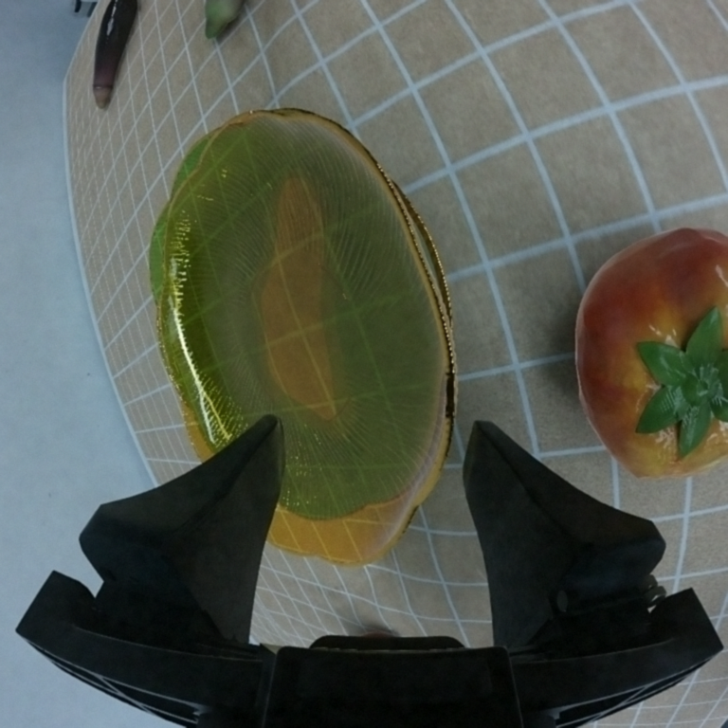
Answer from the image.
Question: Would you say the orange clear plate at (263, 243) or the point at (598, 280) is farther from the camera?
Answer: the orange clear plate at (263, 243)

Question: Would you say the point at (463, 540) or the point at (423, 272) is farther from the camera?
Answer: the point at (463, 540)

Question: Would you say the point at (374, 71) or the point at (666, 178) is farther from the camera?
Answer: the point at (374, 71)

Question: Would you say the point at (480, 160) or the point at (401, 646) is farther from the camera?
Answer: the point at (480, 160)

